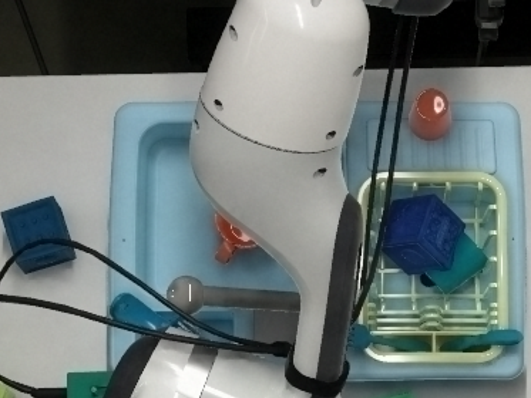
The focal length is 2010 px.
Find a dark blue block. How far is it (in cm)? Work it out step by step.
Position in the image: (409, 226)
Edges: (416, 274), (431, 194)
Apparent size = √((431 - 416)² + (274 - 194)²) = 81 px
Real size ≈ 8.2 cm
Distance = focal length × real size / apparent size = 2010 × 8.2 / 81 = 203.5 cm
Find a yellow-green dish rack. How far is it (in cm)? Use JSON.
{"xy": [442, 336], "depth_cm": 191.8}
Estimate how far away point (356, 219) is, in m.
1.479
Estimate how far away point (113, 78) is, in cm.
201.6
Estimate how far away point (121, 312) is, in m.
1.865
